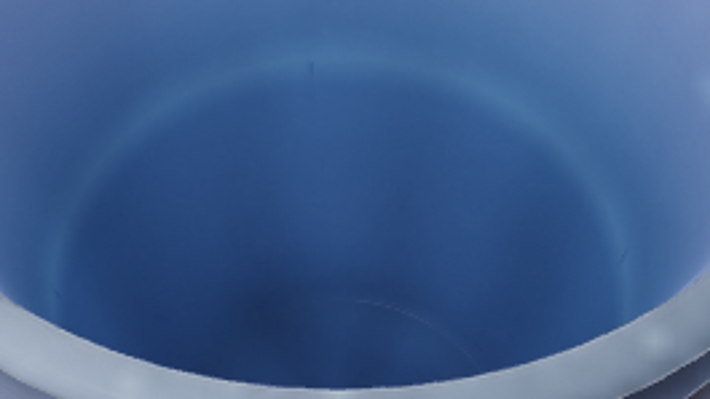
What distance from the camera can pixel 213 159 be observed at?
0.13 metres

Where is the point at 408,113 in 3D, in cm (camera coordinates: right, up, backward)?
(0.6, 1.0, -13.2)

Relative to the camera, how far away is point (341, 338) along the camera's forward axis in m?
0.15

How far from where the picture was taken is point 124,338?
5.03 inches

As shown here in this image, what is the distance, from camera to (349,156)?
138mm

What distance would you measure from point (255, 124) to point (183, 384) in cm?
7.2

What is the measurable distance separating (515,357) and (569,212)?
0.080 feet

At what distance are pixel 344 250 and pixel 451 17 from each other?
38mm

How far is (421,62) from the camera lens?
0.13 meters

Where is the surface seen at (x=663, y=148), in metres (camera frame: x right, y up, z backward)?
(0.028, 0.005, -0.105)

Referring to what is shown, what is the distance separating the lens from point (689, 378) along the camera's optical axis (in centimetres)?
6.9

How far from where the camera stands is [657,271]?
0.10 metres

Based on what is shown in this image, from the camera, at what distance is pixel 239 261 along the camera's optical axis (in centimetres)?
14.4

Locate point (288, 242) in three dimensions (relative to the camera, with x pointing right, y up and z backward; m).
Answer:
(-0.009, -0.005, -0.146)

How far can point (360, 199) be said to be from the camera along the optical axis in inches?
5.59
